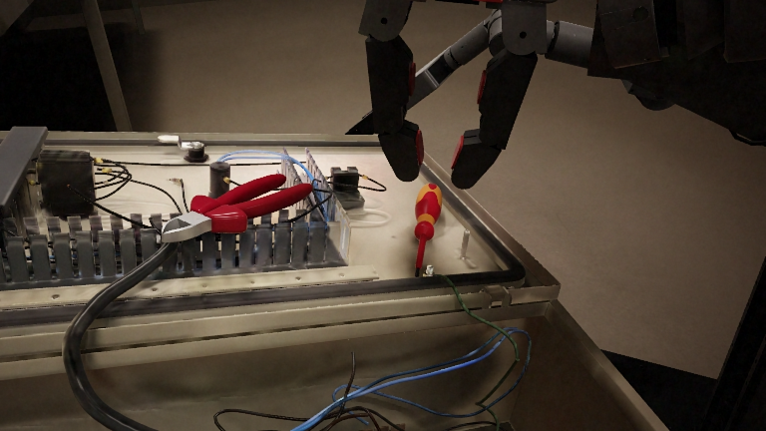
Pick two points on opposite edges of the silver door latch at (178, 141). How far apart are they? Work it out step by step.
True size ≈ 5.1 cm
Edge pixels: (159, 136), (203, 149)
Apparent size = √((203 − 159)² + (149 − 136)²) = 46 px
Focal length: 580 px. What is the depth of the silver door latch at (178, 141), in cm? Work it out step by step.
Depth = focal length × true size / apparent size = 580 × 5.1 / 46 = 64.3 cm
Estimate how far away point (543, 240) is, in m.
2.282
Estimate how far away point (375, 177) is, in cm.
72.0
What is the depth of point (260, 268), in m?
0.495
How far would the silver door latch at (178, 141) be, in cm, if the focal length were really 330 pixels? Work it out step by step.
Depth = focal length × true size / apparent size = 330 × 5.1 / 46 = 36.6 cm
